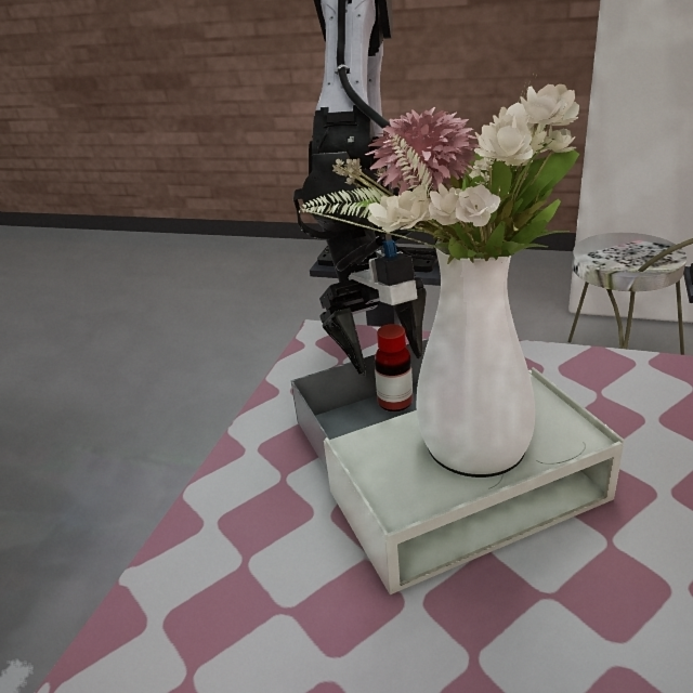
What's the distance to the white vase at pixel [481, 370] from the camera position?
538 mm

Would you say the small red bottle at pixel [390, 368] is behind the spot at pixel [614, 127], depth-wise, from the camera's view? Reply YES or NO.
NO

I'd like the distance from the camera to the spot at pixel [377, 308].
1134 mm

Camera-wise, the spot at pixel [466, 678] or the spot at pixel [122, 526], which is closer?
The spot at pixel [466, 678]

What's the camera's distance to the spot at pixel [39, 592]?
1571 mm

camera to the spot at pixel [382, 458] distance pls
622 mm

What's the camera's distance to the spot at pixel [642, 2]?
1845 mm

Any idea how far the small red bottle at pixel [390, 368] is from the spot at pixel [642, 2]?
1671 mm

